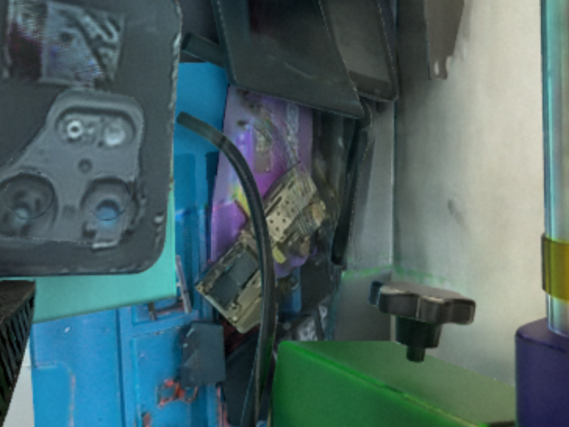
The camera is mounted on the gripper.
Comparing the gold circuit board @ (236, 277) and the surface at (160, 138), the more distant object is the gold circuit board @ (236, 277).
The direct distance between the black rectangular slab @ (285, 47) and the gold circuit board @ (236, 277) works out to 10.8 cm.
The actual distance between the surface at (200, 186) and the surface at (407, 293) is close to 12.5 cm.
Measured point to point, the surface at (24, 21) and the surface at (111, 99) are 2.7 cm apart.
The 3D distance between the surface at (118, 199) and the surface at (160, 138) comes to 1.9 cm.
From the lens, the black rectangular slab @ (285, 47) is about 37.1 cm away.
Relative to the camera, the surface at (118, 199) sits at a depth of 20.5 cm.
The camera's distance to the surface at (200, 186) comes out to 36.2 cm.
